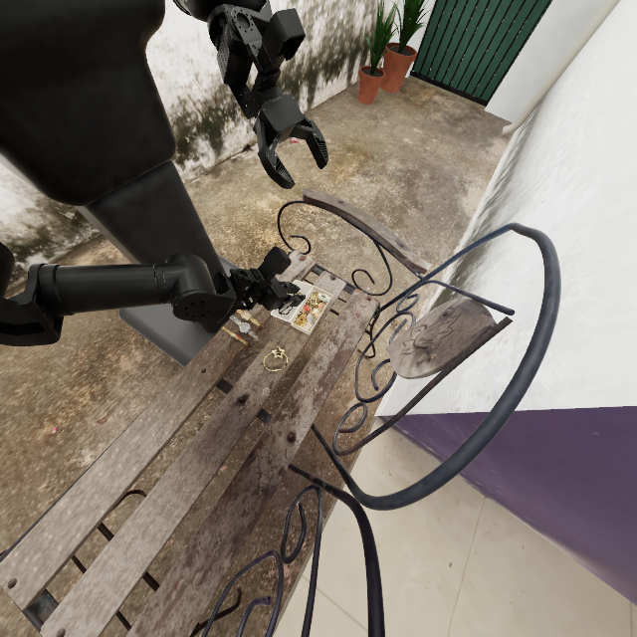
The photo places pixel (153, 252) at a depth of 49.6 centimeters.
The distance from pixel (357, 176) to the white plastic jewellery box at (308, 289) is 154.7 centimeters.
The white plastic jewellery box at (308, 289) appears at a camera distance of 74.3 centimeters.
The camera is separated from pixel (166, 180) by 44.1 centimeters.
